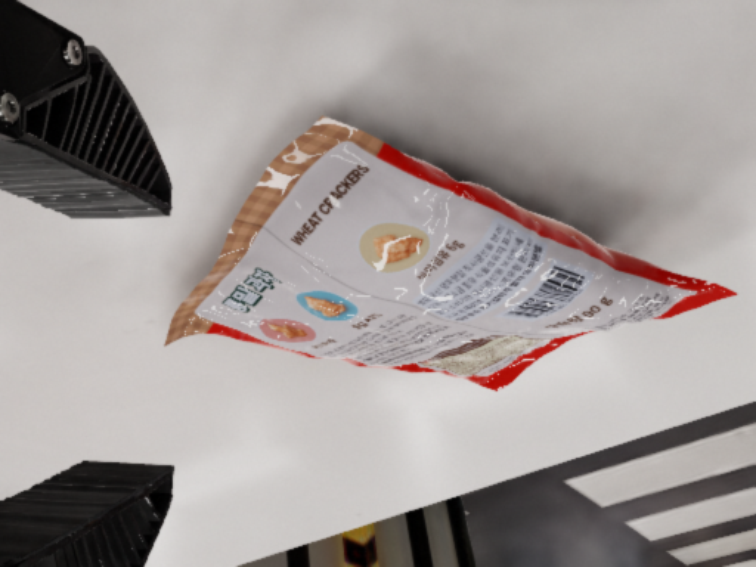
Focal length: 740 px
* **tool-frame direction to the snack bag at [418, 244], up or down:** up
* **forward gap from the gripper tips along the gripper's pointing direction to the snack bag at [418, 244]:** 0.084 m
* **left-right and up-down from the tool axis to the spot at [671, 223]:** right 0.176 m, then up 0.052 m
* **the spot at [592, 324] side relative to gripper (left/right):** right
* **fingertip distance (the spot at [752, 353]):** 0.437 m
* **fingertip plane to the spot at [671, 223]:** 0.194 m
